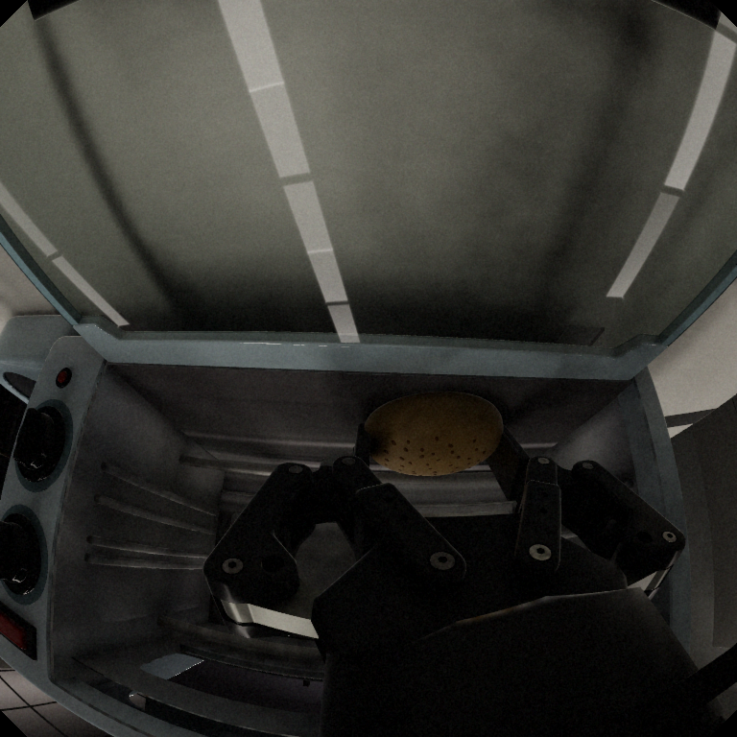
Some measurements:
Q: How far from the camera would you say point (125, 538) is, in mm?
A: ~132 mm
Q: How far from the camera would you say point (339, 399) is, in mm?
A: ~149 mm
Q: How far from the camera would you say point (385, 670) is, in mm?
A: ~37 mm
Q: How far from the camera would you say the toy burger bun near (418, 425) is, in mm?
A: ~135 mm
